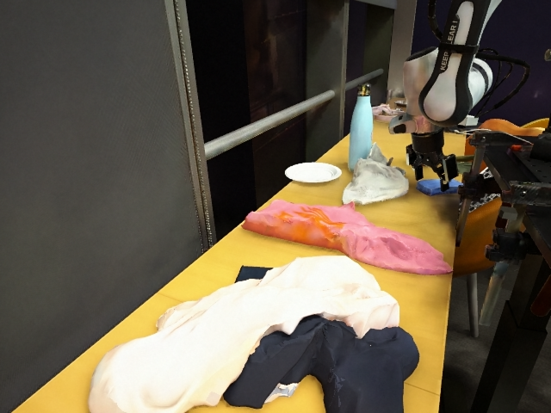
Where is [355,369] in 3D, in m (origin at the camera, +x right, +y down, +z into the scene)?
(0.095, 0.193, 0.416)

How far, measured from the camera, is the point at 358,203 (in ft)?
2.915

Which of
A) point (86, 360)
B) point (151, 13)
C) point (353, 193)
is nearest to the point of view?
point (86, 360)

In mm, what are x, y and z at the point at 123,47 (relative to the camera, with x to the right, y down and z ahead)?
(-231, -241, 535)

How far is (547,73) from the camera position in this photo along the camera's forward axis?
1.965 meters

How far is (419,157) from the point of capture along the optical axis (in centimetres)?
92.0

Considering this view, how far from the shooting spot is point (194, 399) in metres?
0.410

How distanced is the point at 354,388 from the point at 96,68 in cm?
53.9

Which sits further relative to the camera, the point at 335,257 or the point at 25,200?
the point at 335,257

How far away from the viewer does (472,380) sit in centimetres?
126.8

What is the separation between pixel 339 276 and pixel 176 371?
0.255 meters

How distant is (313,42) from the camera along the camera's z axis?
148.2 cm

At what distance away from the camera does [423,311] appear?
55.2cm

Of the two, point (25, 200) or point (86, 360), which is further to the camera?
point (86, 360)

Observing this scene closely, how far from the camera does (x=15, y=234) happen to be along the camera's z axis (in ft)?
1.451

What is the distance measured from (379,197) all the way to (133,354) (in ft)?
2.217

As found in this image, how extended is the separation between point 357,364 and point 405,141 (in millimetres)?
1161
